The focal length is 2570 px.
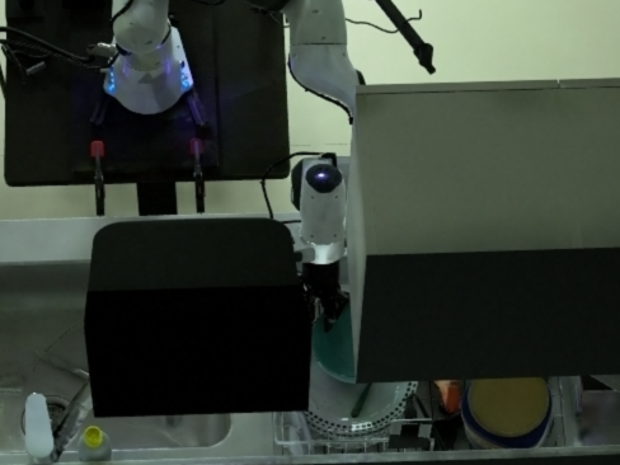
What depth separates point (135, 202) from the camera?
20.496 feet

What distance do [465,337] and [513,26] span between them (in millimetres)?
2260

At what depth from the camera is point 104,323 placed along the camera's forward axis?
169.97 inches

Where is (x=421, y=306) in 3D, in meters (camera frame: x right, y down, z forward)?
(0.186, 0.124, 4.297)

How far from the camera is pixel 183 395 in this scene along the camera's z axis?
454.1 cm

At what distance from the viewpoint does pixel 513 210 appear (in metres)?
4.184

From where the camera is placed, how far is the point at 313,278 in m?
4.879

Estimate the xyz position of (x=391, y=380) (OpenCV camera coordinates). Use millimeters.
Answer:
(145, 261, 4531)

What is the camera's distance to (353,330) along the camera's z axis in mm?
4537

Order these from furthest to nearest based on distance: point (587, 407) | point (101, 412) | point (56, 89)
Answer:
point (56, 89)
point (587, 407)
point (101, 412)

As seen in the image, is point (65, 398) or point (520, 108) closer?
point (520, 108)

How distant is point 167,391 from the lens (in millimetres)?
4525

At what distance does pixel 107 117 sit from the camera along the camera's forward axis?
5.392 meters

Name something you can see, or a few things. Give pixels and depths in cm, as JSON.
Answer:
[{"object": "cabinet", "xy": [546, 84], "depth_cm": 431.0}]

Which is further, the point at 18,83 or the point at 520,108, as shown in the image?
the point at 18,83

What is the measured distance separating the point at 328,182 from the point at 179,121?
0.710 metres

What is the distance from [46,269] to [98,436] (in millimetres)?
549

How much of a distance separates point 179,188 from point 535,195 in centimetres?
218.1
